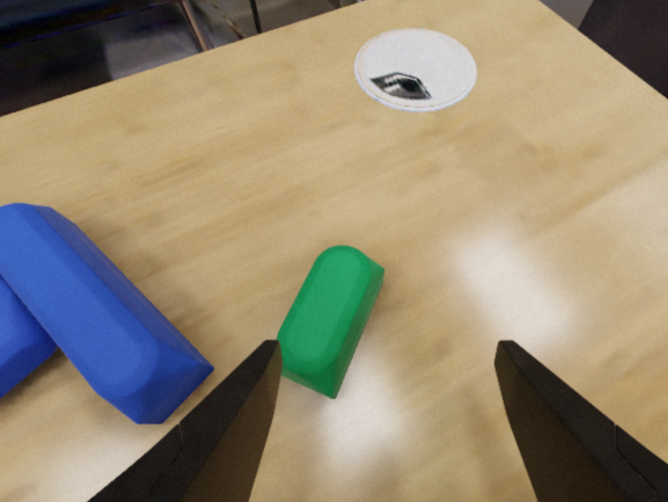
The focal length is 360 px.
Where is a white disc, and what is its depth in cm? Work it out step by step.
Location: (434, 59)
Opposite edges: (358, 67), (474, 67)
Apparent span = 474 − 358 = 116 px
True span ≈ 8.8 cm
Depth = focal length × true span / apparent span = 360 × 8.8 / 116 = 27.3 cm
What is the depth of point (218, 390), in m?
0.09
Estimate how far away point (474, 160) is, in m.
0.24
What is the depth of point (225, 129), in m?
0.25
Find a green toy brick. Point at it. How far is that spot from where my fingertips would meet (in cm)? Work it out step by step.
Where the fingertips would meet: pixel (388, 353), depth ≈ 11.0 cm
Green toy brick: pixel (328, 326), depth ≈ 14.6 cm
Ahead = object depth − fingertip depth = 14.6 − 11.0 = 3.6 cm
Right of the fingertips ≈ -2.3 cm
Down from the fingertips ≈ 0.1 cm
Distance = √(ahead² + right² + down²) = √(3.6² + (-2.3)² + 0.1²) = 4.3 cm
